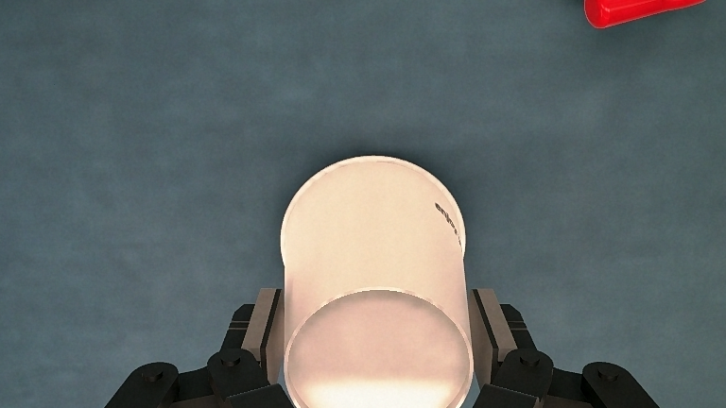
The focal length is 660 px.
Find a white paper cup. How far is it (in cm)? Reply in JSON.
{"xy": [381, 302], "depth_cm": 18.3}
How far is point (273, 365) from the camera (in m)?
0.191
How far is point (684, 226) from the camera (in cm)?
26.7
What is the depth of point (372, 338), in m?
0.187
